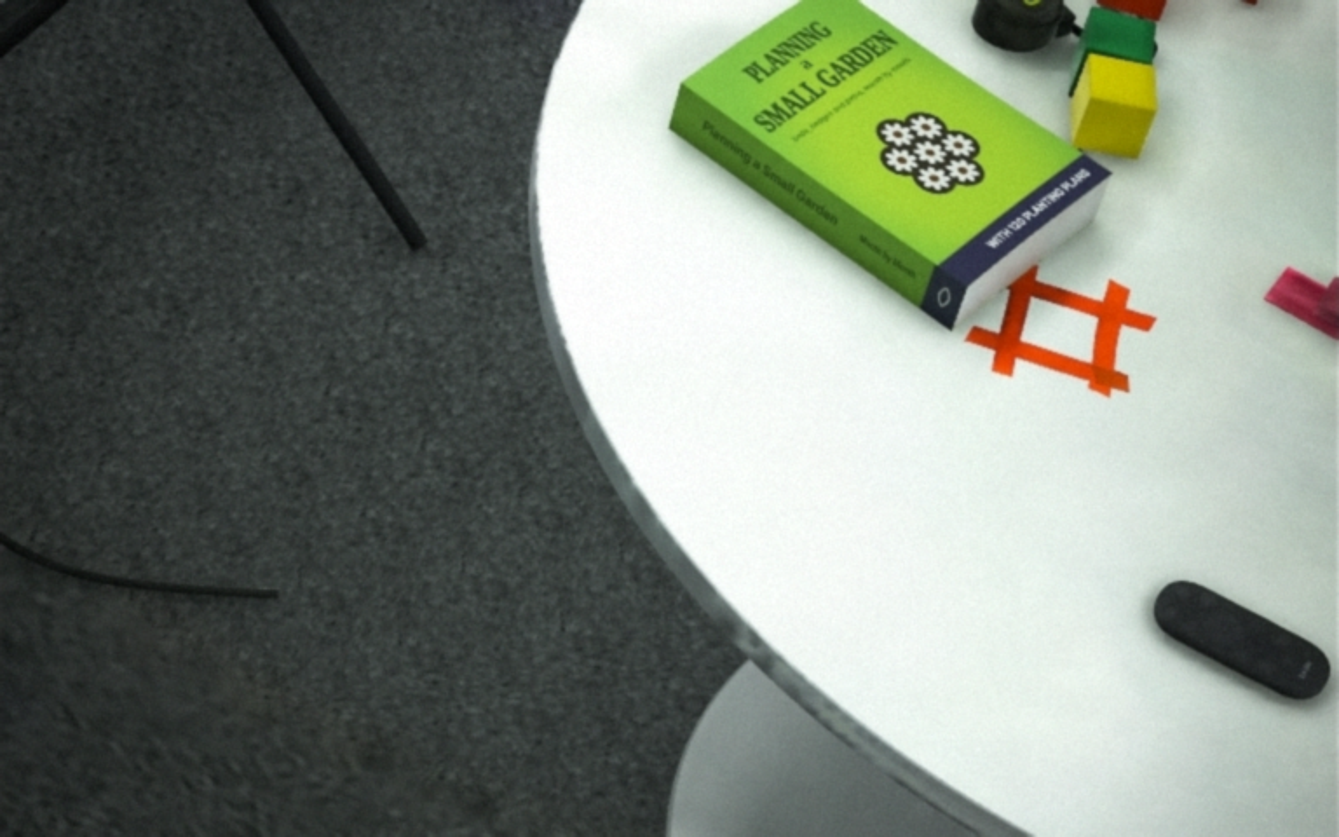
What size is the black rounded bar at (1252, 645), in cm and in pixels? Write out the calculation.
Real size ≈ 11.9 cm
Edge pixels: (1157, 596), (1324, 683)
Apparent size = sqrt((1324 - 1157)^2 + (683 - 596)^2) = 188 px
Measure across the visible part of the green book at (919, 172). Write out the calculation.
Real size ≈ 26.3 cm
Edge pixels: (737, 43), (1041, 259)
Apparent size = sqrt((1041 - 737)^2 + (259 - 43)^2) = 373 px
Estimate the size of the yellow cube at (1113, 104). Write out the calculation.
Real size ≈ 6.9 cm
Edge pixels: (1104, 153), (1123, 59)
Apparent size = sqrt((1123 - 1104)^2 + (153 - 59)^2) = 96 px
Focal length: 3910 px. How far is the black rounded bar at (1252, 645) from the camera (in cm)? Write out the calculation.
Distance from the camera = focal length * real size / apparent size = 3910 * 11.9 / 188 = 247.5 cm
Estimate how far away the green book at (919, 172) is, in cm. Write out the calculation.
Distance from the camera = focal length * real size / apparent size = 3910 * 26.3 / 373 = 275.7 cm
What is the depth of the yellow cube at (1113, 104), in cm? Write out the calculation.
Distance from the camera = focal length * real size / apparent size = 3910 * 6.9 / 96 = 281.0 cm
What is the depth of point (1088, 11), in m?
2.936
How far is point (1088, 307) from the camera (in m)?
2.706
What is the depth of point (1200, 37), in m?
2.943
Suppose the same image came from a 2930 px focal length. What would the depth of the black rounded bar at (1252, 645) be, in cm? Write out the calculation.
Distance from the camera = focal length * real size / apparent size = 2930 * 11.9 / 188 = 185.5 cm
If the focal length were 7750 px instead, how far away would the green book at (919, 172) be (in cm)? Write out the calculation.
Distance from the camera = focal length * real size / apparent size = 7750 * 26.3 / 373 = 546.4 cm
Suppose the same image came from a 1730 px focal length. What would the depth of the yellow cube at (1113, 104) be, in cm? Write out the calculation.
Distance from the camera = focal length * real size / apparent size = 1730 * 6.9 / 96 = 124.3 cm
